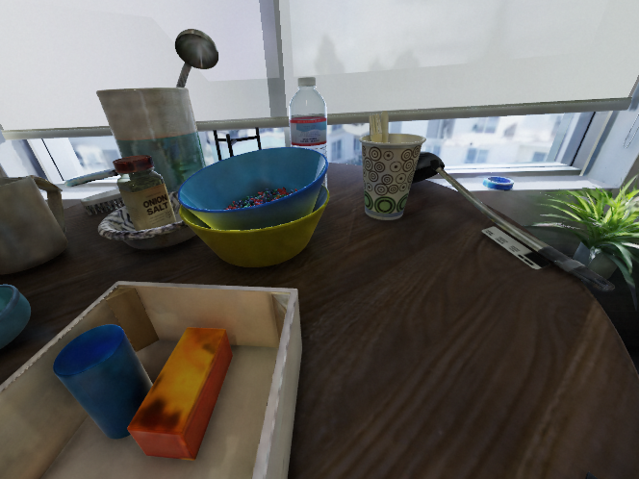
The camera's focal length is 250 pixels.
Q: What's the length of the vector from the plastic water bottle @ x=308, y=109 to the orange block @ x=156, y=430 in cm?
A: roughly 38.3 cm
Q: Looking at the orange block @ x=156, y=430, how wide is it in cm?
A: roughly 3.9 cm
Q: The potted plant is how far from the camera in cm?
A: roughly 73.0 cm
